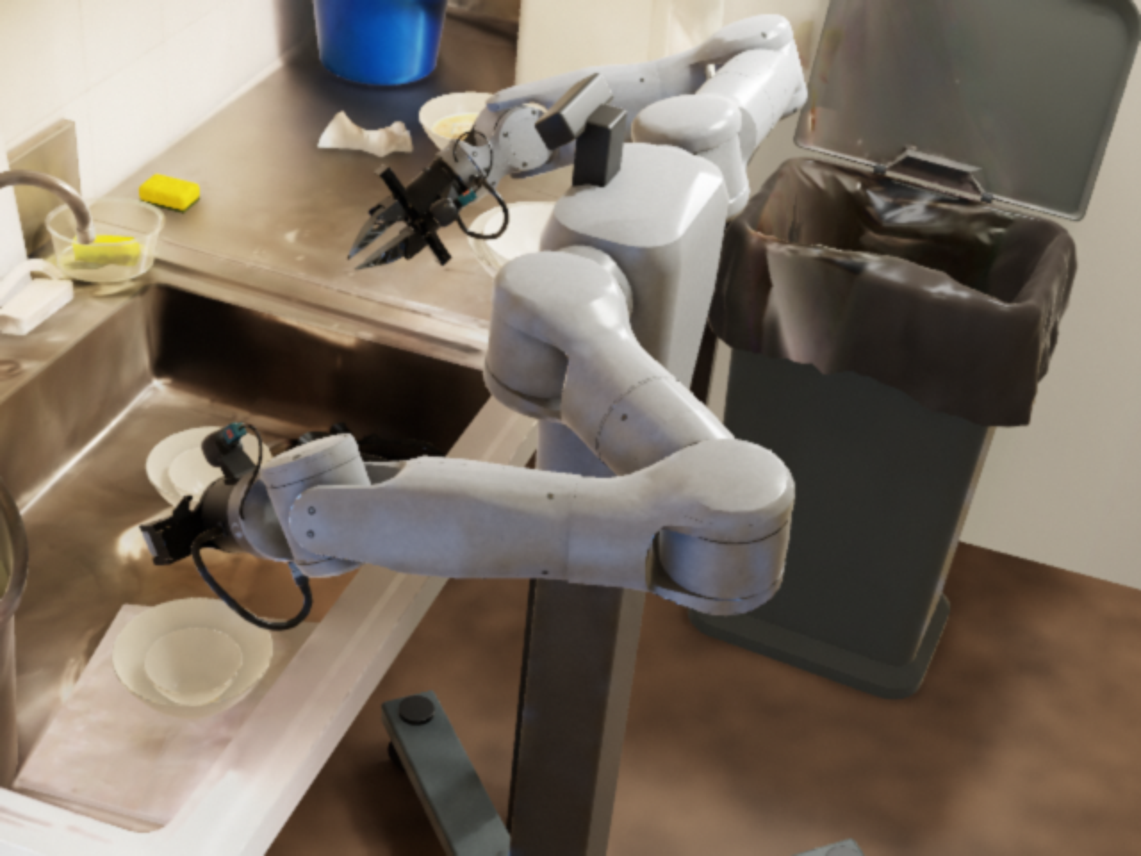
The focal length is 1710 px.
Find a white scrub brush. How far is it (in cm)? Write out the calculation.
Pixel: (11, 314)
Opposite edges: (10, 272), (45, 319)
Size in the image = sqrt((45 - 10)^2 + (319 - 272)^2) = 59 px
Real size: about 6.9 cm
Distance from the camera = focal length * real size / size in the image = 1710 * 6.9 / 59 = 200.0 cm
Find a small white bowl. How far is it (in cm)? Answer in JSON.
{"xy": [173, 658], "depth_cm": 180.7}
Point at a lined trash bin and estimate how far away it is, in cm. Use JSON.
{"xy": [979, 270], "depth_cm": 278.8}
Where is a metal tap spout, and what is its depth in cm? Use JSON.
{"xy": [72, 195], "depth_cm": 186.0}
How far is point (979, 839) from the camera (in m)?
2.719
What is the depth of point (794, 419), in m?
2.750
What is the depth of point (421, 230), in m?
2.077
